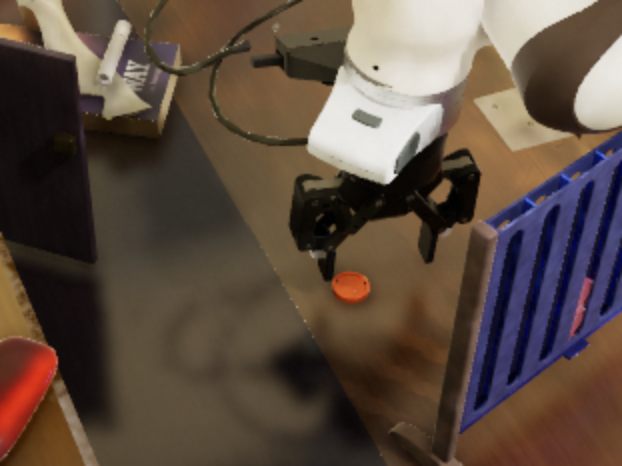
The blue slatted panel near x=529, y=273 sits 93.1 cm from the camera.
The distance from the camera to the point at x=495, y=225 is 88.0 cm.
The photo places the point at x=89, y=77 at a depth of 127.0 cm.
The distance of the blue slatted panel near x=529, y=273 from the point at x=51, y=303 is about 40.6 cm.
distance from the point at x=605, y=149 to the point at x=477, y=235 is roughly 12.8 cm
The depth of the point at x=53, y=305 is 112.8 cm.
From the lens, the point at x=605, y=149 is about 93.3 cm away.
